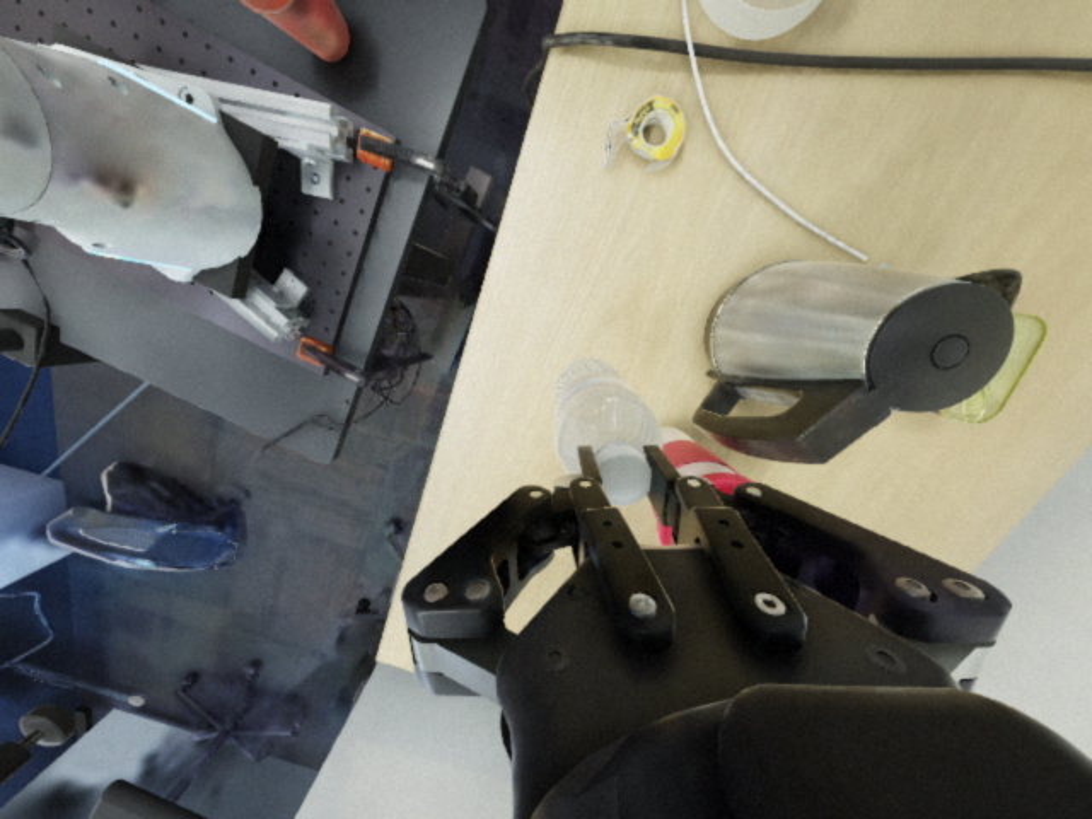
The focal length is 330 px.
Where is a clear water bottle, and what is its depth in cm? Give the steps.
Location: (601, 405)
Edges: (554, 422), (642, 398)
Size in pixels = sqrt((642 - 554)^2 + (422 - 398)^2) = 91 px
Real size: about 5.3 cm
Distance from the camera = focal length * real size / size in pixels = 330 * 5.3 / 91 = 19.2 cm
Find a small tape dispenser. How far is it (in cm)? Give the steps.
Location: (620, 132)
Edges: (609, 129), (683, 135)
Size in pixels = sqrt((683 - 609)^2 + (135 - 129)^2) = 74 px
Real size: about 7.0 cm
Distance from the camera = focal length * real size / size in pixels = 330 * 7.0 / 74 = 31.2 cm
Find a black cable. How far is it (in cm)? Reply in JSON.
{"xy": [1045, 63], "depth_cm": 29.3}
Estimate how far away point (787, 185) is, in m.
0.34
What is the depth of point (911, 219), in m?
0.34
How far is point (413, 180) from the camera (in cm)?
39.3
